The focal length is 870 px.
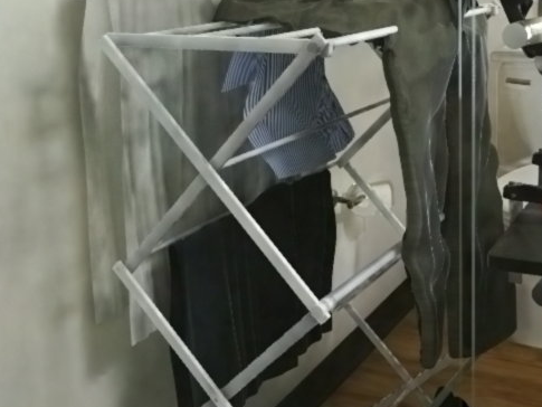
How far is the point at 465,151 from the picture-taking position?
151.7 centimetres

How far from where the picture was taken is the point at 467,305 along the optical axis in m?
1.59

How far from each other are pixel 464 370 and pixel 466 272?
229 mm

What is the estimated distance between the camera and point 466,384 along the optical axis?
7.637ft

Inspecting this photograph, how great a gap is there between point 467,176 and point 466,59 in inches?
8.09

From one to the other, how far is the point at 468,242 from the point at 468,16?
405 mm

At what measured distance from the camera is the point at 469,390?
90.31 inches

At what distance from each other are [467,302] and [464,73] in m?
0.42

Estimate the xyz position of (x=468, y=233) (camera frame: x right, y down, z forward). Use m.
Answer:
(0.352, 0.053, 1.545)

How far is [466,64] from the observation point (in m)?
1.48

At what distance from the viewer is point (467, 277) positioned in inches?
61.79

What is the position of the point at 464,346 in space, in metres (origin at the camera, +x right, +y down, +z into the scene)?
(0.357, 0.263, 1.615)

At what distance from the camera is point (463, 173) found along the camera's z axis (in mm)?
1513

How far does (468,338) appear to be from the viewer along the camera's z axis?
5.286ft

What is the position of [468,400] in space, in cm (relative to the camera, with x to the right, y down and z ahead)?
(50.6, 50.5, 224.7)

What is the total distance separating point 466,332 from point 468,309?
0.05 metres

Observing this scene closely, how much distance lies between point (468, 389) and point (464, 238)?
0.89 metres

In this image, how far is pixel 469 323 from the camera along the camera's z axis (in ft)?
5.25
